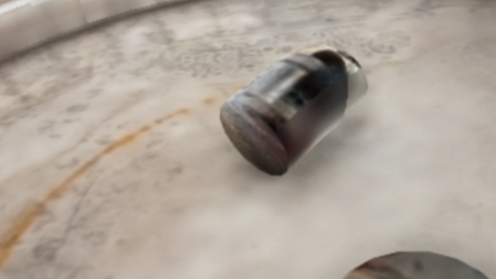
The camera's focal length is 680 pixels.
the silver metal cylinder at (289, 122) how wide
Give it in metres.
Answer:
0.03 m
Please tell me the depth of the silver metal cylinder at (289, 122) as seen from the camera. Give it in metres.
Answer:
0.21 m
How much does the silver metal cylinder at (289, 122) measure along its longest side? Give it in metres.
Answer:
0.05 m
